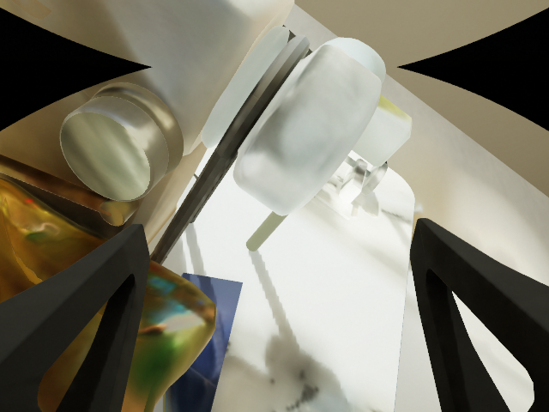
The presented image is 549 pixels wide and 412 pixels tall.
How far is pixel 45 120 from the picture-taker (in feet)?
0.811

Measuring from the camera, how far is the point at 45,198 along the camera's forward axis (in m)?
0.280

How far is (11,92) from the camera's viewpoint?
1.6cm

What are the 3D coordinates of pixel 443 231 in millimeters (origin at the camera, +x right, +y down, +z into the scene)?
(43, 6, 116)

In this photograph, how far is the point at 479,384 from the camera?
0.108 meters

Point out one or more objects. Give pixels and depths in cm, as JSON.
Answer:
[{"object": "thin brown bar", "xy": [26, 172], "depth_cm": 25.5}, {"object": "short cylindrical knob", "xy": [109, 131], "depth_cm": 20.3}]

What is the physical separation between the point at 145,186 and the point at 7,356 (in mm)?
151

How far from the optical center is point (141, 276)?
13.0 centimetres

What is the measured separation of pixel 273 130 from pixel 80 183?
126 mm

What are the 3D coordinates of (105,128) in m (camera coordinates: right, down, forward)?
(-0.074, -0.034, 0.202)

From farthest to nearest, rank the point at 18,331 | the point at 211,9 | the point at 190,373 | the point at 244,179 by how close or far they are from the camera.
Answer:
the point at 190,373
the point at 244,179
the point at 211,9
the point at 18,331

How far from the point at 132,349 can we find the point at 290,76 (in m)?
0.149

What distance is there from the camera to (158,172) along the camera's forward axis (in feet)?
0.703

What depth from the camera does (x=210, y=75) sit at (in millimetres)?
206

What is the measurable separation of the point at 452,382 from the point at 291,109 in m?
0.135

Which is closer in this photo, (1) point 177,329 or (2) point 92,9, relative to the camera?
(2) point 92,9

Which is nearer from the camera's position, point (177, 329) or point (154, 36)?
point (154, 36)

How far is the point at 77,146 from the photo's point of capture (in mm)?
214
